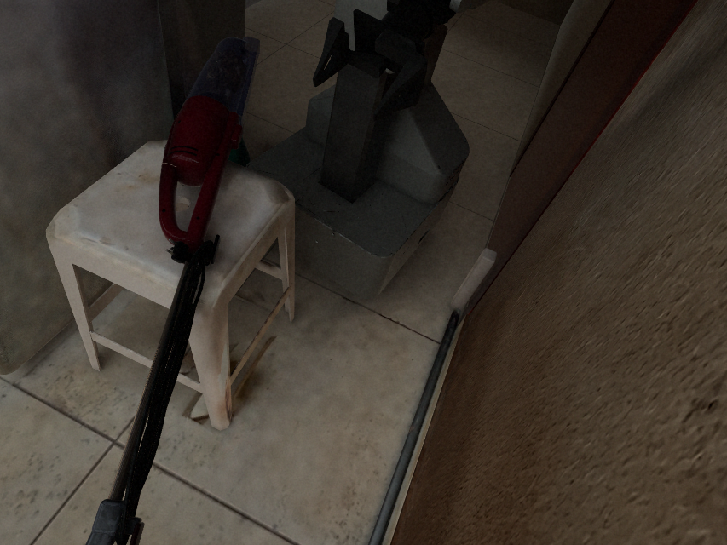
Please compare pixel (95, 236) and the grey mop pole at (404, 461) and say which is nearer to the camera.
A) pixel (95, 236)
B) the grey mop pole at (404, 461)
A)
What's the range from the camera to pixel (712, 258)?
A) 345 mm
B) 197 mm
A)
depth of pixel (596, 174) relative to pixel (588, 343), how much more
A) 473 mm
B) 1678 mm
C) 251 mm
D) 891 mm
C)
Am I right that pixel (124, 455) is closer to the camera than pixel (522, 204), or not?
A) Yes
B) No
A)
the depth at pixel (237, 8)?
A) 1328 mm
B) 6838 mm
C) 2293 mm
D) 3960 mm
A)
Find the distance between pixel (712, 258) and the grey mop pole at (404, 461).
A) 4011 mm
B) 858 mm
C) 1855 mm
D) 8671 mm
B)
